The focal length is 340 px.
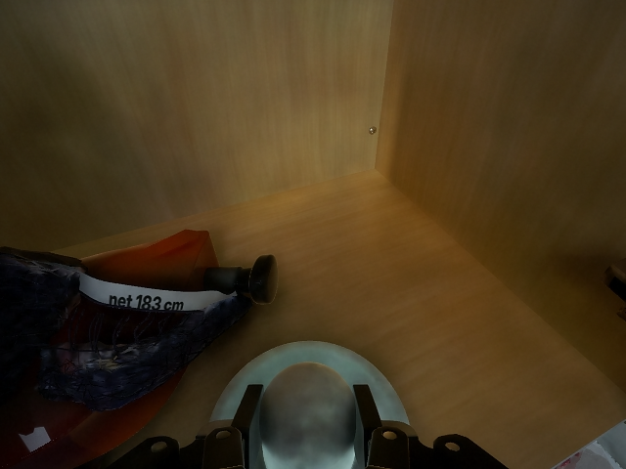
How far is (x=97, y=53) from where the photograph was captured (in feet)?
0.767

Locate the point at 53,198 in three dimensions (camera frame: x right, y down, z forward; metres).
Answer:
(-0.214, -0.029, 0.280)

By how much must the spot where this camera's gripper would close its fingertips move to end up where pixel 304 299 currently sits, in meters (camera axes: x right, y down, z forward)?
(-0.004, -0.029, 0.102)

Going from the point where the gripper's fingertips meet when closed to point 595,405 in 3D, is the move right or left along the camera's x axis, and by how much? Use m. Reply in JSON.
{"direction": "right", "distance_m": 0.167}

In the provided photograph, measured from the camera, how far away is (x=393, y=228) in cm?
32.1

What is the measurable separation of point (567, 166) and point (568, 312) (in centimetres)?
9.6

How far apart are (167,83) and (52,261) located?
155 millimetres

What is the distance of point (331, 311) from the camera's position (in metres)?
0.252

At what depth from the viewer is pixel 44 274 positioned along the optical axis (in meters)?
0.161

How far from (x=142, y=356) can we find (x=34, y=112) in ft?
0.656

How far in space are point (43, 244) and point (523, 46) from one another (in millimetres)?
395

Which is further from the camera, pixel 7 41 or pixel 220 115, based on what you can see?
pixel 220 115

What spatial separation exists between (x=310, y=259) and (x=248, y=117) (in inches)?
5.44

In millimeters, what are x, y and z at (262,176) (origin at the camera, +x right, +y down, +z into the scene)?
(-51, -59, 347)

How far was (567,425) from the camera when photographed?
0.191 meters

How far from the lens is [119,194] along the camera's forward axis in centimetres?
30.0

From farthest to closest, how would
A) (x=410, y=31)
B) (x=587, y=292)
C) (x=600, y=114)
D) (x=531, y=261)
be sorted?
(x=410, y=31)
(x=531, y=261)
(x=587, y=292)
(x=600, y=114)

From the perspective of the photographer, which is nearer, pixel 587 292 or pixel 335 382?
pixel 335 382

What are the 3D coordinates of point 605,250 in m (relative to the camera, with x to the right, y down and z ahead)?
(0.165, 0.009, 0.191)

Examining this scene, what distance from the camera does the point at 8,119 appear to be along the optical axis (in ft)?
0.776

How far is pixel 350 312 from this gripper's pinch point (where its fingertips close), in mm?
100

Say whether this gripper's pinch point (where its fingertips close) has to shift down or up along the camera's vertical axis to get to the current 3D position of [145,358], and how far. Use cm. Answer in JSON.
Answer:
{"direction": "up", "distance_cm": 2.0}

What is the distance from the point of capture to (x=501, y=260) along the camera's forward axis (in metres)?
0.263

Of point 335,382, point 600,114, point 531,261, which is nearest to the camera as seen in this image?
point 335,382

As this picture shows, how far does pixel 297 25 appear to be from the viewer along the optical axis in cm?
27.4

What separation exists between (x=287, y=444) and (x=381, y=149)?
314mm

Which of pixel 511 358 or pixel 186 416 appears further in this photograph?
pixel 511 358
